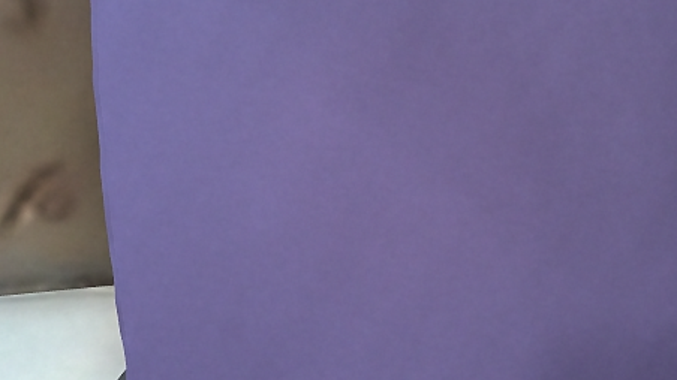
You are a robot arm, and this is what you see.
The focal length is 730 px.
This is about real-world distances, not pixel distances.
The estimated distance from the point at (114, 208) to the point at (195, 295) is 2 cm.
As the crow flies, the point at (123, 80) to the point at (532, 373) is 8 cm.
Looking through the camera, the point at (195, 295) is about 13 cm away.
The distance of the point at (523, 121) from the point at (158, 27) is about 6 cm.
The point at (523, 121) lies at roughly 11 cm from the camera.
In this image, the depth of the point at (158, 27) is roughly 12 cm.
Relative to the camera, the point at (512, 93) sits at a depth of 11 cm.
